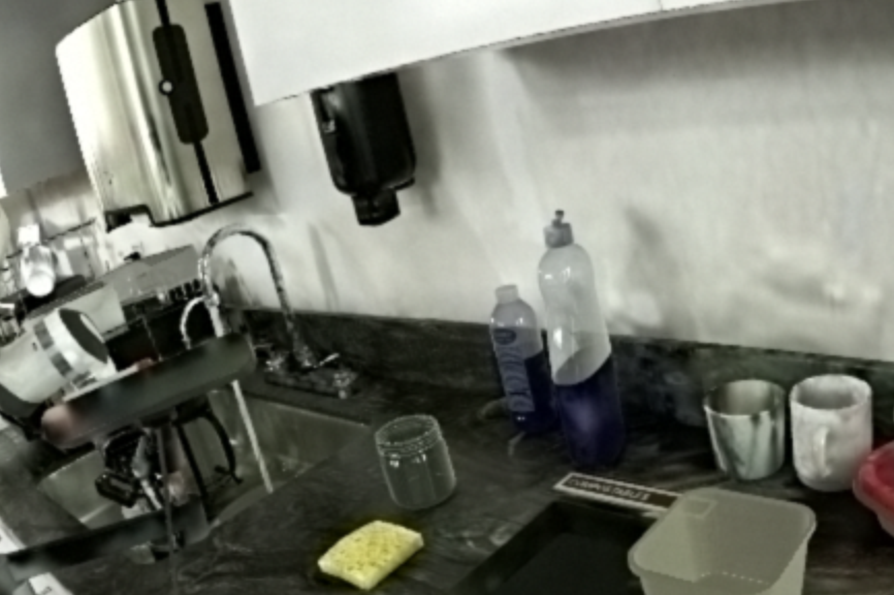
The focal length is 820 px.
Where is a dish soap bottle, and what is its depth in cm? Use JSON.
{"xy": [585, 405], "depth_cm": 86.0}
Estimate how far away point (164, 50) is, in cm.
112.0
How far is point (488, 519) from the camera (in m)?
0.853
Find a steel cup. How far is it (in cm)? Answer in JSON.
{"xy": [752, 453], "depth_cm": 79.5}
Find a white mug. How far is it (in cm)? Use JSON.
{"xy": [831, 439], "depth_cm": 73.3}
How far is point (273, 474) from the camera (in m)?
1.397
